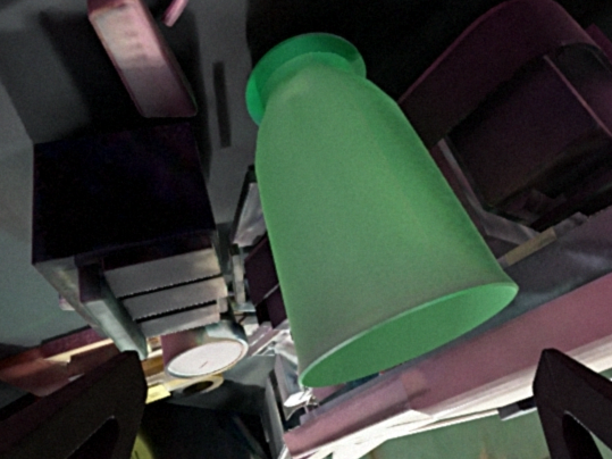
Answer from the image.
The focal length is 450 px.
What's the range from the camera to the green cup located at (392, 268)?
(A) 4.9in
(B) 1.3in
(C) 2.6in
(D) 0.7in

(A) 4.9in

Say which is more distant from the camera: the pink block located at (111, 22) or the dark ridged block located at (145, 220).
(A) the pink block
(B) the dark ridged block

(B) the dark ridged block

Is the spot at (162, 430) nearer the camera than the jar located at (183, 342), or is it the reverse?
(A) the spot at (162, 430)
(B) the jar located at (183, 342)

(B) the jar located at (183, 342)

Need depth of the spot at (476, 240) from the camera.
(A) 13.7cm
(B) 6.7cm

(A) 13.7cm

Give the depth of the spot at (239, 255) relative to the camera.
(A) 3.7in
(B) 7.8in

(B) 7.8in

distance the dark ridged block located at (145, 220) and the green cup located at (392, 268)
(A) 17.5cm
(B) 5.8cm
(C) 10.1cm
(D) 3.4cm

(C) 10.1cm

